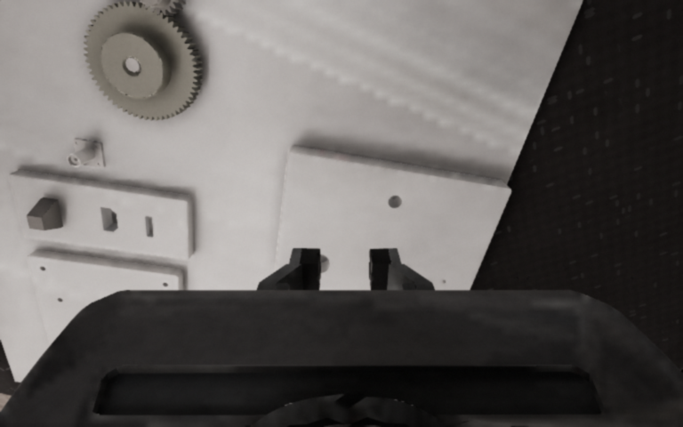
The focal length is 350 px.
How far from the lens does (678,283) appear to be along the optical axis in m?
0.296

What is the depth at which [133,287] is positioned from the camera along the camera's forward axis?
27.5cm

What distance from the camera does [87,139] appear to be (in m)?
0.231

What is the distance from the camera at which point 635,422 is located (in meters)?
0.088

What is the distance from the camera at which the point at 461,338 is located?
4.61 inches

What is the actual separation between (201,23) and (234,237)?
14.2 cm

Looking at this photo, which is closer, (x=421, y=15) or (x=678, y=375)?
(x=678, y=375)

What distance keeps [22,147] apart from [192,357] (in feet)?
0.732

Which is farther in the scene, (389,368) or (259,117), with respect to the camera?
(259,117)

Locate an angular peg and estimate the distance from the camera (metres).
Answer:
(45, 211), 0.232 metres

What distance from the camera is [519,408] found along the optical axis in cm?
9.7

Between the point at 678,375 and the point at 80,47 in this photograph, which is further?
the point at 80,47

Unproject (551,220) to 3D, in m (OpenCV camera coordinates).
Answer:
(0.160, 0.005, 0.268)

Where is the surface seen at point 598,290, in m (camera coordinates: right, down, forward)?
(0.218, 0.065, 0.299)

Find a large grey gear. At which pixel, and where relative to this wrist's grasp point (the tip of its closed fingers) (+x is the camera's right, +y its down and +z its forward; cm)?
(129, 25), offset (-11.8, -12.7, 0.0)

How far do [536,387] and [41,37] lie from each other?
11.60 inches

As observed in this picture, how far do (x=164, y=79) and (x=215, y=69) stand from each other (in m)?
0.030

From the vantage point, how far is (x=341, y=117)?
22.6 centimetres

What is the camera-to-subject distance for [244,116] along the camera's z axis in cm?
22.5
